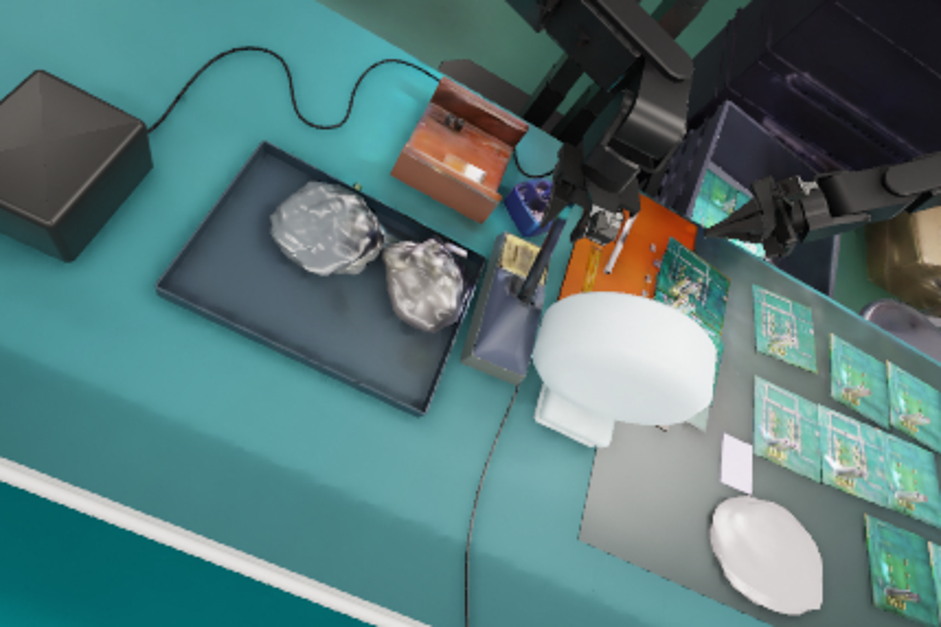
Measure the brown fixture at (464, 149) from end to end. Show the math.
Real size ≈ 17.1 cm
Opposite edges: (436, 201), (490, 103)
Apparent size = √((490 - 436)² + (201 - 103)²) = 112 px
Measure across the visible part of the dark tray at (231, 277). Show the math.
Real size ≈ 34.0 cm
Opposite edges: (206, 215), (457, 334)
Apparent size = √((457 - 206)² + (334 - 215)²) = 278 px
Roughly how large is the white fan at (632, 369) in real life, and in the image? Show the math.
Real size ≈ 19.0 cm
Opposite edges: (537, 369), (714, 369)
Apparent size = 714 - 537 = 177 px
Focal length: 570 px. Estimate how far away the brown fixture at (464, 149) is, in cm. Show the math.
Depth = focal length · real size / apparent size = 570 · 17.1 / 112 = 87.0 cm
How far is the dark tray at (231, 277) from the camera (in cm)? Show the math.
Depth = focal length · real size / apparent size = 570 · 34.0 / 278 = 69.7 cm
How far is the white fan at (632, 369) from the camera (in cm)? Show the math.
Depth = focal length · real size / apparent size = 570 · 19.0 / 177 = 61.2 cm
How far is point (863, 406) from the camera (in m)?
0.96
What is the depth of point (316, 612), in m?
0.56
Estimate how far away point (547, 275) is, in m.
0.80
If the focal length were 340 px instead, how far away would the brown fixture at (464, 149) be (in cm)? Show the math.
Depth = focal length · real size / apparent size = 340 · 17.1 / 112 = 51.9 cm
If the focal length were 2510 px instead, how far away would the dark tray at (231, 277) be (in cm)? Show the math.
Depth = focal length · real size / apparent size = 2510 · 34.0 / 278 = 307.0 cm
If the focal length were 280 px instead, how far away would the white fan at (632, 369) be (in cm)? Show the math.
Depth = focal length · real size / apparent size = 280 · 19.0 / 177 = 30.1 cm
